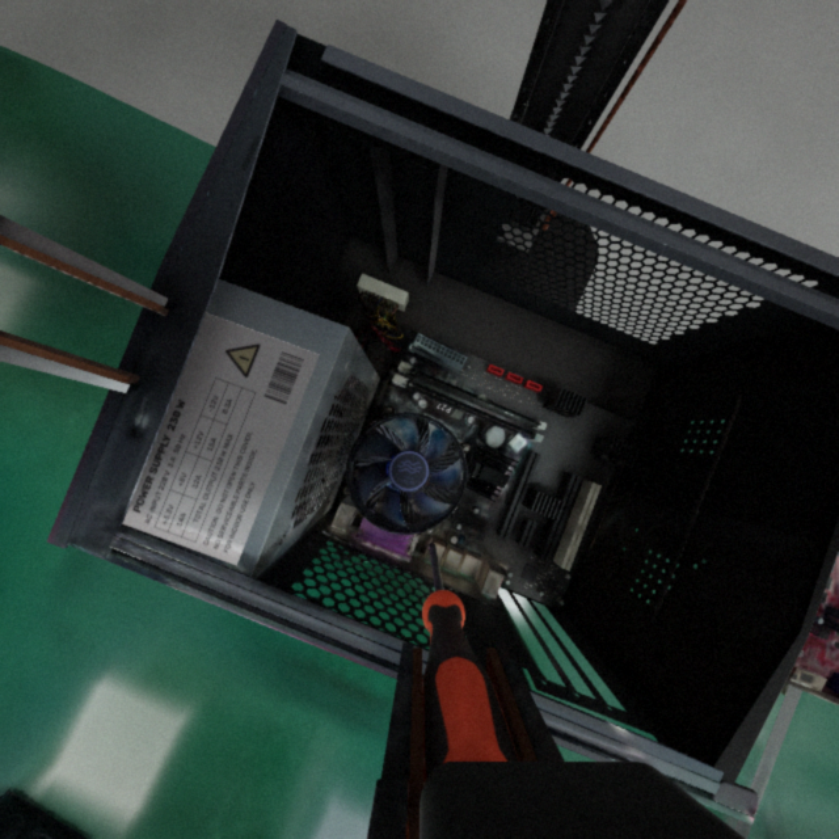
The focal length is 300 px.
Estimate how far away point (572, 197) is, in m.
0.150
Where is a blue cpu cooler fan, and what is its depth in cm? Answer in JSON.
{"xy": [388, 464], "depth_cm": 24.0}
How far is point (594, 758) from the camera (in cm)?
13.8
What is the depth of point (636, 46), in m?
0.387
